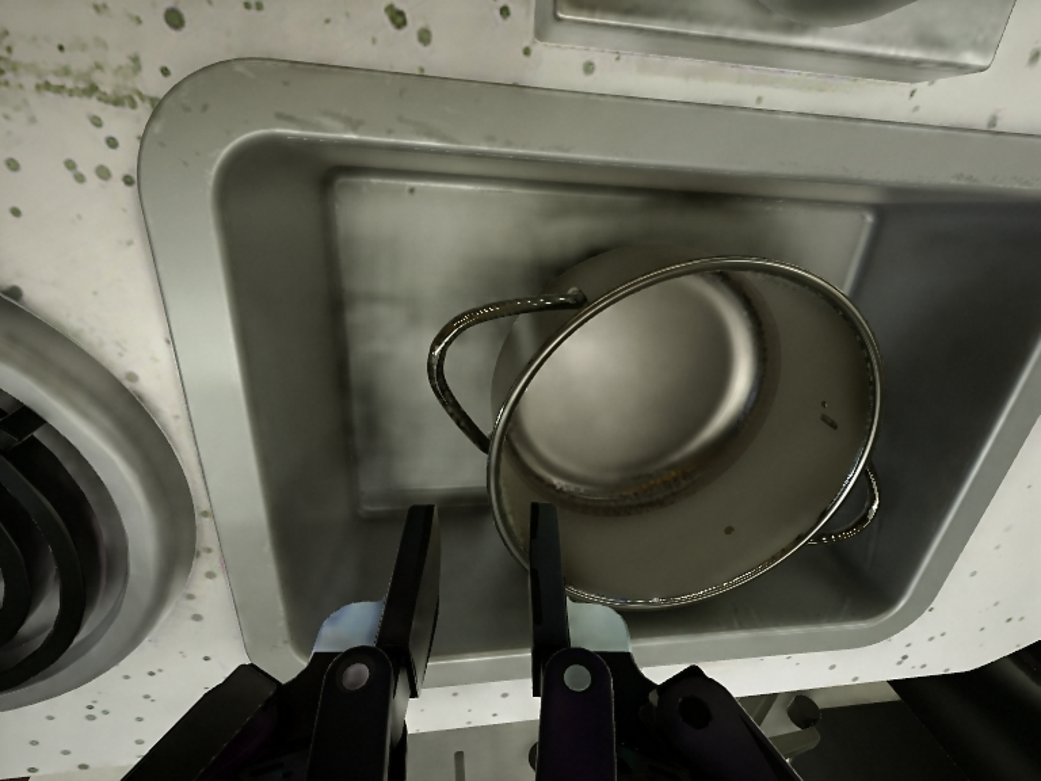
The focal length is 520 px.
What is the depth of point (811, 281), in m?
0.143
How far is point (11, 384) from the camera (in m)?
0.109
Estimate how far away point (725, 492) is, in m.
0.222
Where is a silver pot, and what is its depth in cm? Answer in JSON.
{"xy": [724, 467], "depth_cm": 23.0}
